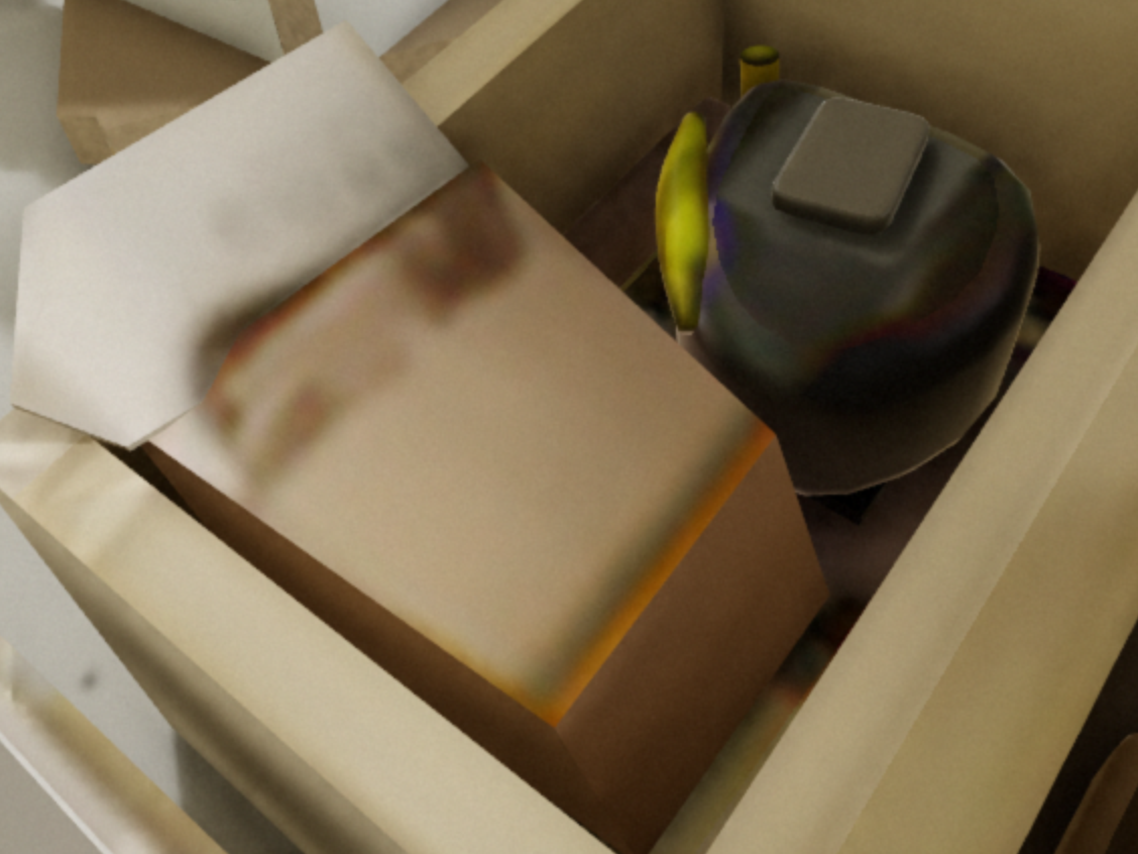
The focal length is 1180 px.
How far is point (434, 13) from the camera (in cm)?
32.5
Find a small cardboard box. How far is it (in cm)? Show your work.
Location: (325, 317)
Endpoints: (105, 159), (784, 658)
Apparent span = sqrt((784 - 105)**2 + (658 - 159)**2) = 843 px
Real span ~ 11.8 cm
Depth = focal length * real span / apparent span = 1180 * 11.8 / 843 = 16.5 cm
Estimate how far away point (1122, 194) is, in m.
0.208
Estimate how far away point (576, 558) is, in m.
0.148
